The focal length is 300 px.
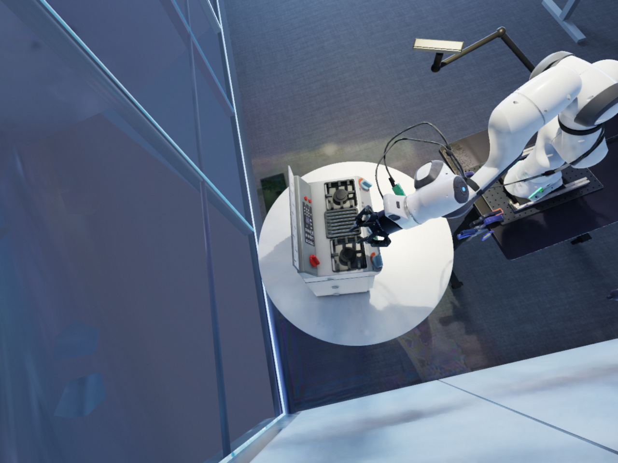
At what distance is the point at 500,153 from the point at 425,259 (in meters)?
0.652

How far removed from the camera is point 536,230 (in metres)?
1.269

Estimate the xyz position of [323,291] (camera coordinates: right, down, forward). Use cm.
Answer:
(5.9, 25.1, 124.2)

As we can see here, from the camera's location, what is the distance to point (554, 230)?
49.51 inches

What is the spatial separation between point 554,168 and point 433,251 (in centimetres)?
52.8

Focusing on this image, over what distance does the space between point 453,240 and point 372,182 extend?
0.854m

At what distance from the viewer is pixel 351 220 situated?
1052 mm

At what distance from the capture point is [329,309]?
4.312 feet

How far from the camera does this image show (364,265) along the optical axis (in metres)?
1.012

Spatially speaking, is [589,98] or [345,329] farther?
[345,329]

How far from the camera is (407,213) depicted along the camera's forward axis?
2.562ft

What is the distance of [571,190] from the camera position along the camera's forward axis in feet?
4.236

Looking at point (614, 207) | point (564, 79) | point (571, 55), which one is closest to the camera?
point (564, 79)

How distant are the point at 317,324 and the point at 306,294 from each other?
0.456 feet

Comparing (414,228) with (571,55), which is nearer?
(571,55)

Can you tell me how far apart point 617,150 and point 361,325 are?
1389 mm

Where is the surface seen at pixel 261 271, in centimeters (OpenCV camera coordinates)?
(-22.9, 19.4, 143.0)

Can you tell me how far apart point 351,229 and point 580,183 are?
1.087 metres

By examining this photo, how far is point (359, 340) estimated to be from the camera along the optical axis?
1248mm

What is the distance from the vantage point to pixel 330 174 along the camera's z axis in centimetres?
156.4

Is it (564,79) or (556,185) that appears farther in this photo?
(556,185)

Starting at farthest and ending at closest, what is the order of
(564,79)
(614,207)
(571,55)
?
1. (614,207)
2. (571,55)
3. (564,79)

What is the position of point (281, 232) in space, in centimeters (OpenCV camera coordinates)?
(-13.6, 0.4, 148.9)
